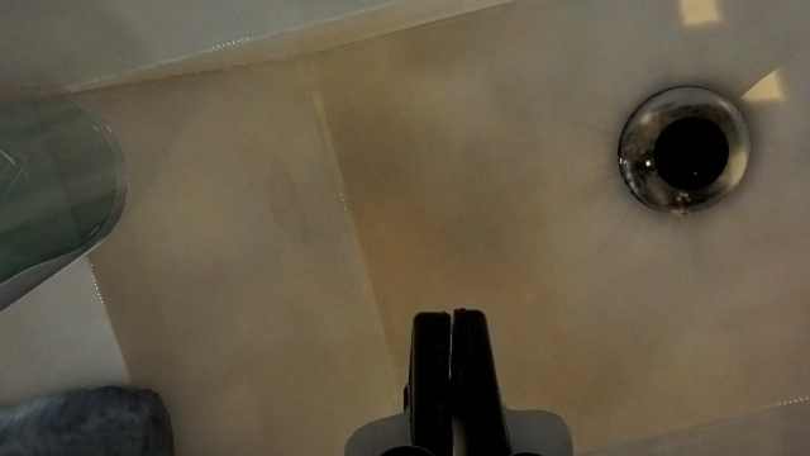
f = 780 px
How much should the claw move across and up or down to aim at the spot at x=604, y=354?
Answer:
Right 4.2 in / down 7.6 in.
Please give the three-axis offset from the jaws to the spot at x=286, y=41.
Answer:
Left 2.3 in / up 0.2 in / forward 7.4 in.
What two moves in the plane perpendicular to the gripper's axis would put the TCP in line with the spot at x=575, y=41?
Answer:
Right 3.2 in / down 1.0 in.
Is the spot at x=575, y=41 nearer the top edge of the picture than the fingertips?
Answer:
Yes.
